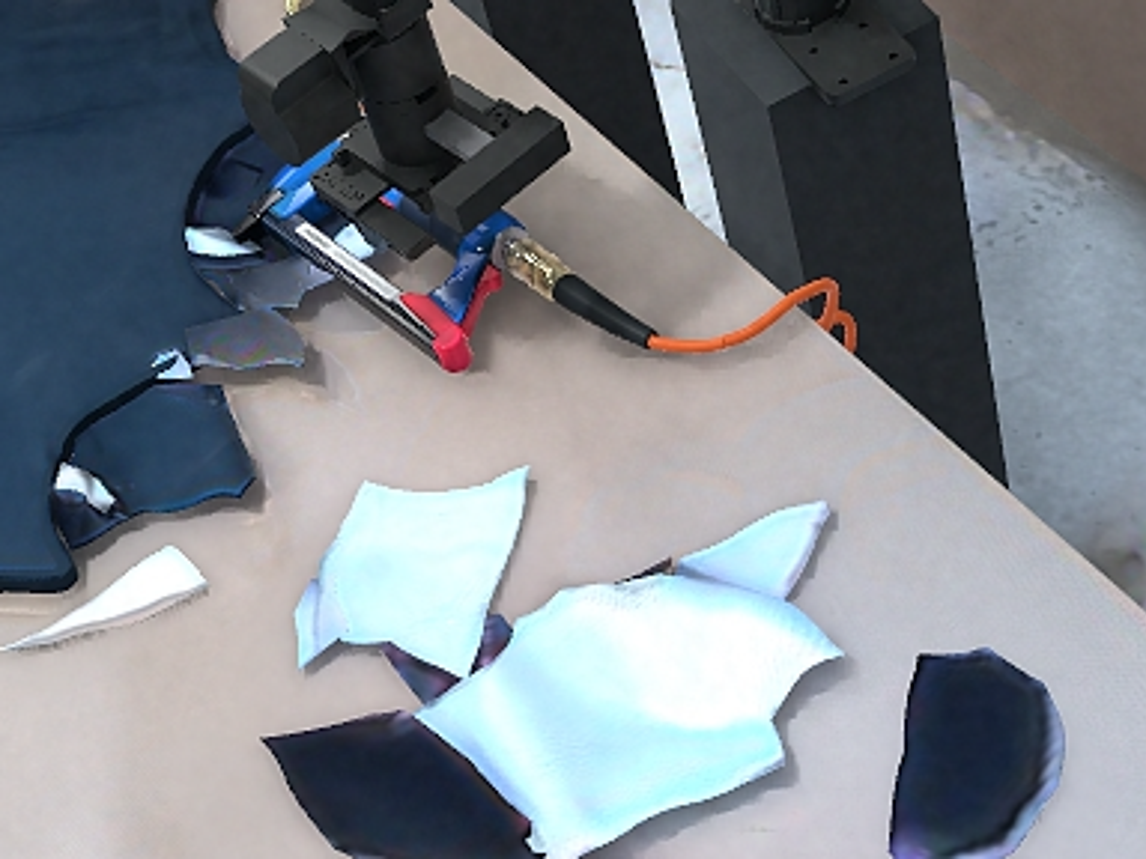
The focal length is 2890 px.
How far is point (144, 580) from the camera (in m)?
1.781
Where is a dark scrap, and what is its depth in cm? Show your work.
Position in the image: (992, 720)
Edge pixels: (904, 747), (1061, 770)
Size in the image = √((1061 - 904)² + (770 - 747)²) = 159 px
Actual size ≈ 8.9 cm
Depth = focal length × actual size / size in the image = 2890 × 8.9 / 159 = 161.8 cm
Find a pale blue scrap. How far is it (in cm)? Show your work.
Position in the image: (386, 580)
Edge pixels: (319, 570), (494, 586)
Size in the image = √((494 - 319)² + (586 - 570)²) = 176 px
Actual size ≈ 11.0 cm
Depth = focal length × actual size / size in the image = 2890 × 11.0 / 176 = 180.6 cm
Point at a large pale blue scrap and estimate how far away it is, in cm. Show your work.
Position in the image: (664, 675)
Edge pixels: (322, 832), (808, 619)
Size in the image = √((808 - 322)² + (832 - 619)²) = 531 px
Actual size ≈ 30.1 cm
Depth = focal length × actual size / size in the image = 2890 × 30.1 / 531 = 163.8 cm
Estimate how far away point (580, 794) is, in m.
1.612
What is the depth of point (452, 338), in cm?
184.1
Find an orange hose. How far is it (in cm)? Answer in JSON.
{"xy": [831, 287], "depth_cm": 186.7}
